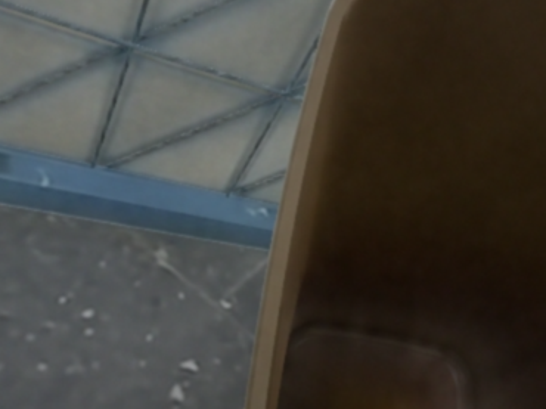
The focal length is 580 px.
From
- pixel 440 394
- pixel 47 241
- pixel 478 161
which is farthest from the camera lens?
pixel 47 241

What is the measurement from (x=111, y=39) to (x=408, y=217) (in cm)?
22.5

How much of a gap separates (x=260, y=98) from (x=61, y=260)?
0.182 metres

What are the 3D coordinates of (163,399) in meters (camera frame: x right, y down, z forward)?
(-0.069, 0.122, 0.355)

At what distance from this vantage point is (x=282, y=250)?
0.103 metres

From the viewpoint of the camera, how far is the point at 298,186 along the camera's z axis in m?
0.109

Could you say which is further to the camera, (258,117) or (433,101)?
(258,117)

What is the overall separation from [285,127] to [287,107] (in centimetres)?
1.9

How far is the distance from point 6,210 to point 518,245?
13.12 inches

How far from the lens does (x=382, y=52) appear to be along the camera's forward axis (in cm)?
16.1

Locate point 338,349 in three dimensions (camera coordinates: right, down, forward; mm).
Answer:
(42, 93, 363)

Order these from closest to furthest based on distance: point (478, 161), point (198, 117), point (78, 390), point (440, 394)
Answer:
point (478, 161), point (78, 390), point (440, 394), point (198, 117)

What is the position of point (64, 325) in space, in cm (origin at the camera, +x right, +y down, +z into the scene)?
(-13.1, 7.6, 36.3)

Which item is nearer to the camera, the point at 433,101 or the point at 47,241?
the point at 433,101

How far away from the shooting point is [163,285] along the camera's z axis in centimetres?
42.2

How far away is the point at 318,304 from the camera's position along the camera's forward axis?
334 millimetres

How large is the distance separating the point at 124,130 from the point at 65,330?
0.151 metres

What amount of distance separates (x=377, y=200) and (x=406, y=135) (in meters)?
0.040

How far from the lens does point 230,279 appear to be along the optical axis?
0.456 m

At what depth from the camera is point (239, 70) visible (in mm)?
415

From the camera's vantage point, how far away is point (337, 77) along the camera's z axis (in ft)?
0.475

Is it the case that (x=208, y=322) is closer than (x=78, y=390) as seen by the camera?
No

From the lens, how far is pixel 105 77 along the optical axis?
1.314ft
